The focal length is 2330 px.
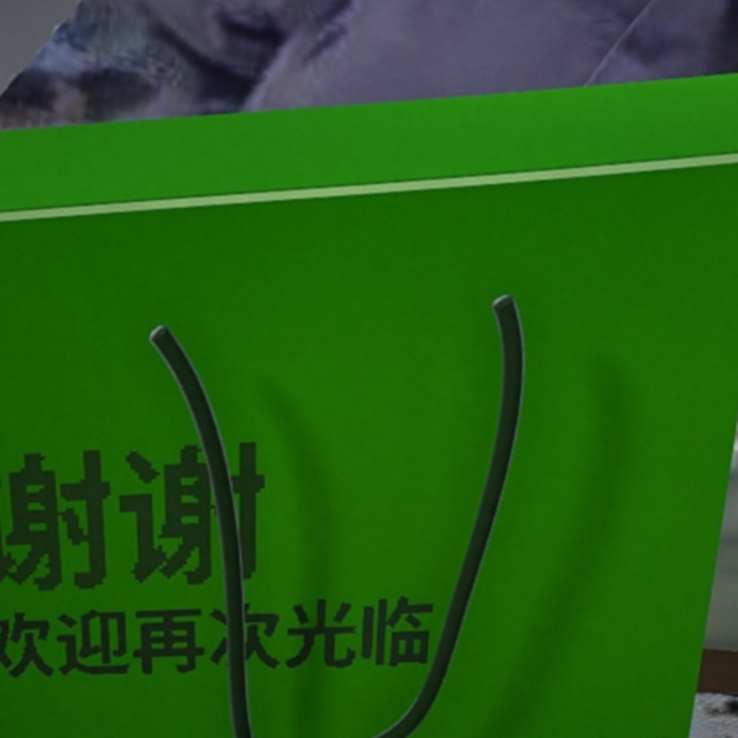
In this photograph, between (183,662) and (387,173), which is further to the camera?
(183,662)

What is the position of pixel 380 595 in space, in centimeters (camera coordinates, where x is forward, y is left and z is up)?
(51.4, -0.3, -5.0)

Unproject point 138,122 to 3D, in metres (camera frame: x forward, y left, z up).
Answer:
(0.473, 0.047, 0.050)

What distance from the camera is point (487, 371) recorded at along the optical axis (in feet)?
1.583

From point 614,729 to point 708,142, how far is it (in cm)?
14.9

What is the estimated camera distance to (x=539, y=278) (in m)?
0.472

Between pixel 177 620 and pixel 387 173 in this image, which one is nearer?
pixel 387 173

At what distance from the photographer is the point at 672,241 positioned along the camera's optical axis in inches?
18.54

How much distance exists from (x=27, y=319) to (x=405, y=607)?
0.361 ft

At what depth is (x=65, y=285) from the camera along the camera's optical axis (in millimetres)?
462

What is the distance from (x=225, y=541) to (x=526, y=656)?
84 millimetres

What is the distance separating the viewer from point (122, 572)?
0.508 metres

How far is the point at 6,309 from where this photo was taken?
46.5cm

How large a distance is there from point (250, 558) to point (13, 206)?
10.0 centimetres

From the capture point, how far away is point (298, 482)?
0.495m

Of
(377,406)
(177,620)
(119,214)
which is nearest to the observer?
(119,214)

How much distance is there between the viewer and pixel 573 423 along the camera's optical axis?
49.1cm

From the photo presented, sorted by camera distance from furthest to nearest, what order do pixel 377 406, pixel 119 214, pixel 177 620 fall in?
pixel 177 620, pixel 377 406, pixel 119 214

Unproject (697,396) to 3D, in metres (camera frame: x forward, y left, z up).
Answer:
(0.491, -0.069, -0.006)

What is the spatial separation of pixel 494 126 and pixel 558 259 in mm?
30

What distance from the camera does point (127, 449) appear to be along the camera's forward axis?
488 mm

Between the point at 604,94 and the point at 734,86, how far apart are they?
0.088 ft

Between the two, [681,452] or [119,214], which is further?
[681,452]
